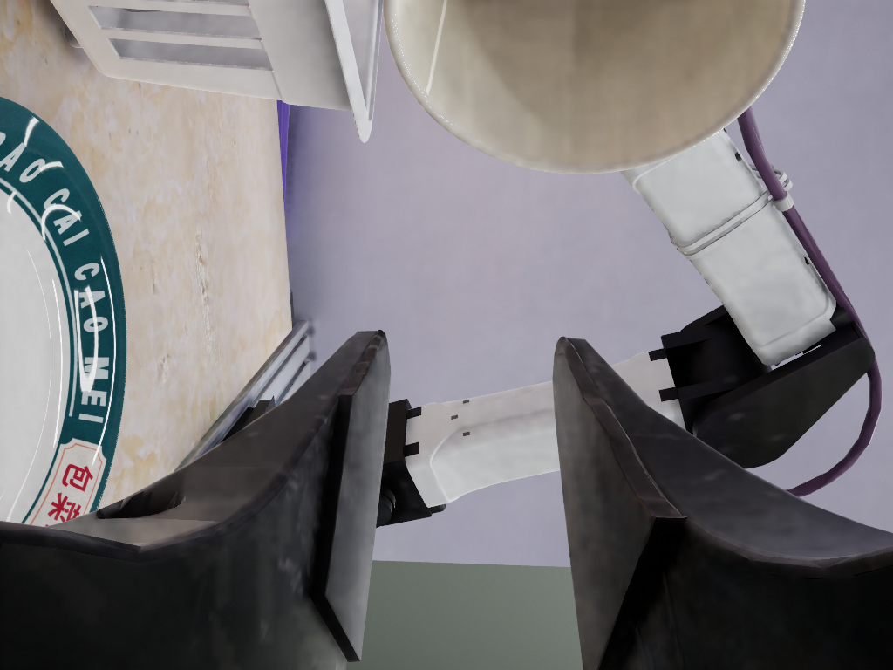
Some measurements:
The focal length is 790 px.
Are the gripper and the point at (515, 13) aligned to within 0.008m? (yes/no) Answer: no
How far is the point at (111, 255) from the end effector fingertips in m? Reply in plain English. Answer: Looks like 0.277m.
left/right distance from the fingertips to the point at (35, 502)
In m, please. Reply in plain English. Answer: My estimate is 0.180m to the left.
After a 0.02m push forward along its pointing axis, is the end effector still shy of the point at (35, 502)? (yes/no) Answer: yes
